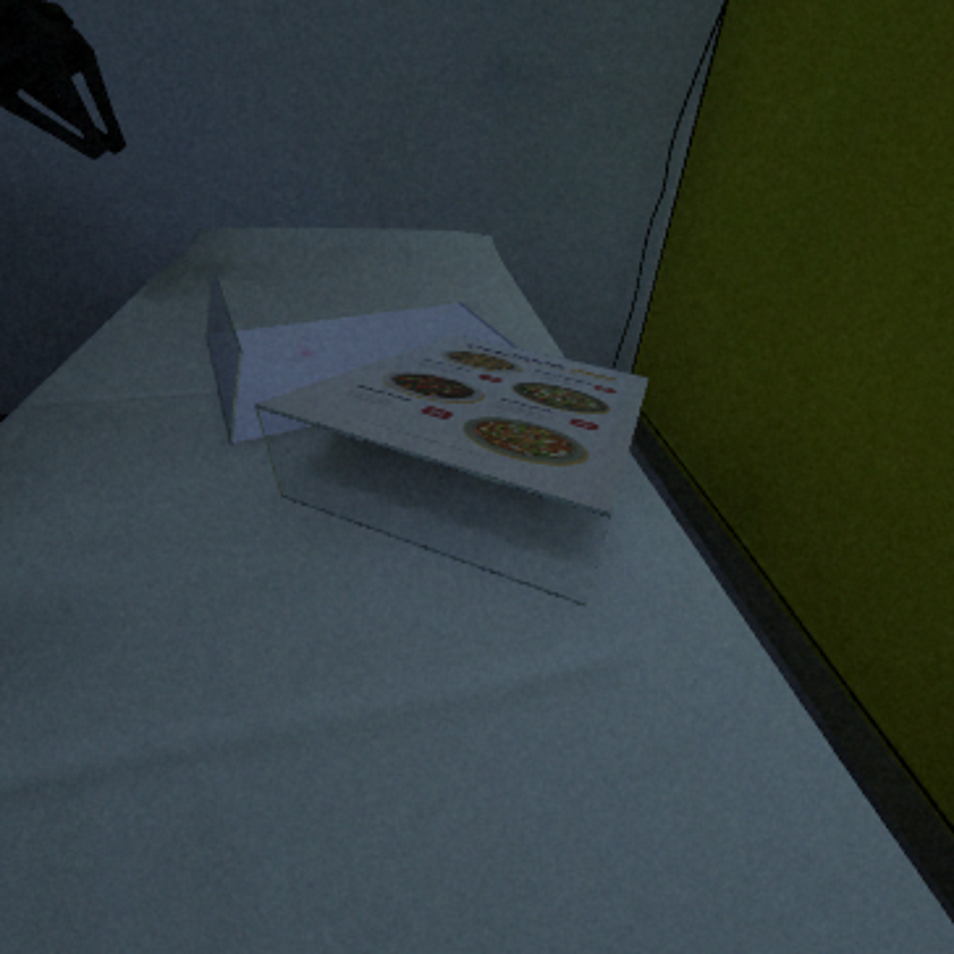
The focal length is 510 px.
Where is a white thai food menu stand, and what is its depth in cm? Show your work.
Pixel: (538, 462)
Endpoints: (273, 398), (618, 492)
Apparent span = √((618 − 273)² + (492 − 398)²) = 358 px
Physical span ≈ 20.7 cm
Distance = focal length × physical span ÷ apparent span = 510 × 20.7 ÷ 358 = 29.5 cm
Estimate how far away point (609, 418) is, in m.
0.369
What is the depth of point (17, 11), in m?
0.372
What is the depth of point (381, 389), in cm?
35.1
